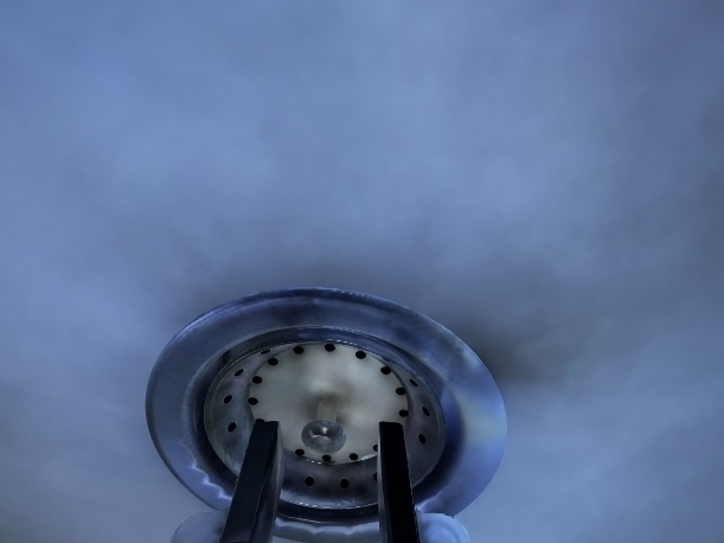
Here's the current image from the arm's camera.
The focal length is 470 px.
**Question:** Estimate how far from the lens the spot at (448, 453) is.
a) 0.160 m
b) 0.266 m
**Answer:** a

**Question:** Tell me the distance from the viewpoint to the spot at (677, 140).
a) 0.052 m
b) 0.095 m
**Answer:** b

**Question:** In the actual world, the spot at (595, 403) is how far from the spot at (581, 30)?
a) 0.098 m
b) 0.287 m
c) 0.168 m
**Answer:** a

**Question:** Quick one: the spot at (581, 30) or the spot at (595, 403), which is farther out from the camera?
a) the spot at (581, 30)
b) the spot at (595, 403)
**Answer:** b

